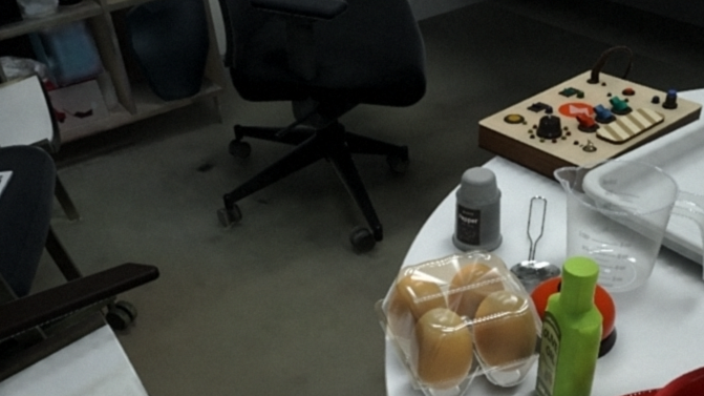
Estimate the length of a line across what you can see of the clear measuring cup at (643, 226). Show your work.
Real size ≈ 9.3 cm
Endpoints: (635, 160), (650, 273)
Apparent size = √((650 − 635)² + (273 − 160)²) = 114 px
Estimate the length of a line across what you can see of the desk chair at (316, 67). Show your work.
Real size ≈ 49.8 cm
Endpoints: (231, 78), (425, 54)
Apparent size = √((425 − 231)² + (78 − 54)²) = 195 px
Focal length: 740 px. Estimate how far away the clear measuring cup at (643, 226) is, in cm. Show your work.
Depth = focal length × real size ÷ apparent size = 740 × 9.3 ÷ 114 = 60.4 cm
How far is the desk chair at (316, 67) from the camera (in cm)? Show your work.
Depth = focal length × real size ÷ apparent size = 740 × 49.8 ÷ 195 = 189.0 cm
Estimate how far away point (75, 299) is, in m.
0.985
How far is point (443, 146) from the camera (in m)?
2.380
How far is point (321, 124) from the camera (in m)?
1.886
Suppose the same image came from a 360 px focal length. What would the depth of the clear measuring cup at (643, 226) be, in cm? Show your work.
Depth = focal length × real size ÷ apparent size = 360 × 9.3 ÷ 114 = 29.4 cm
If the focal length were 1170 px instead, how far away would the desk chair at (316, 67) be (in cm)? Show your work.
Depth = focal length × real size ÷ apparent size = 1170 × 49.8 ÷ 195 = 298.8 cm
